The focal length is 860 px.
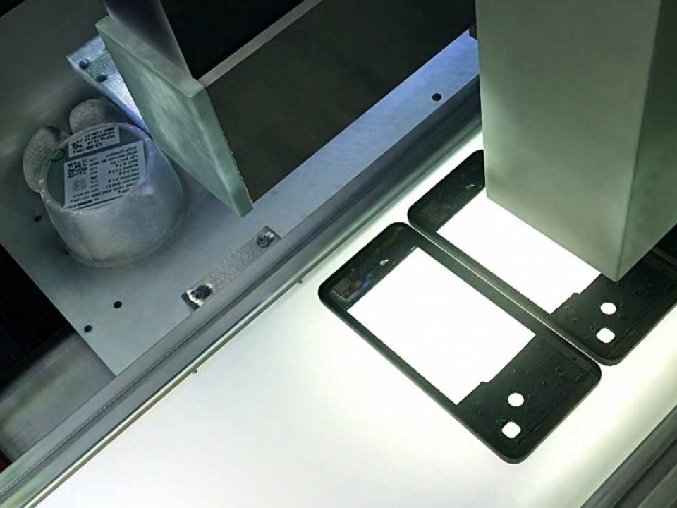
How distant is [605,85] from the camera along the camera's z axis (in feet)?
1.15

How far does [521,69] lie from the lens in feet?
1.26

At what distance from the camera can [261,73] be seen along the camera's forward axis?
13.32 inches

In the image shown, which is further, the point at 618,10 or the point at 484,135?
the point at 484,135

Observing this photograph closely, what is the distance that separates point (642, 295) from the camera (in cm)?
52.9

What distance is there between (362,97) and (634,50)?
12.0 centimetres

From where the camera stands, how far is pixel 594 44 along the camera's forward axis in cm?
33.8

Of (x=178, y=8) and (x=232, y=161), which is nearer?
(x=178, y=8)

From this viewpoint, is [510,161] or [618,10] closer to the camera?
[618,10]

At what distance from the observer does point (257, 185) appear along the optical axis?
0.37 meters

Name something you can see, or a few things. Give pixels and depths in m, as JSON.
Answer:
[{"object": "labeled rounded container", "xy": [123, 183], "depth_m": 0.694}]

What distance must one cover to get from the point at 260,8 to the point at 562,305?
0.966 ft

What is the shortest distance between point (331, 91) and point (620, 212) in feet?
0.47

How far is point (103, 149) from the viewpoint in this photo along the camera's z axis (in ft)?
2.37

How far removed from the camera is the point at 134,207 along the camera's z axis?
69.2 cm

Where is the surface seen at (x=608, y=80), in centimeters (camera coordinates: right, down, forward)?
(10.7, -6.9, 34.6)

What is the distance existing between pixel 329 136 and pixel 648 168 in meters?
0.14

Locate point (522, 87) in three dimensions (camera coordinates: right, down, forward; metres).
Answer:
(0.083, -0.075, 0.393)
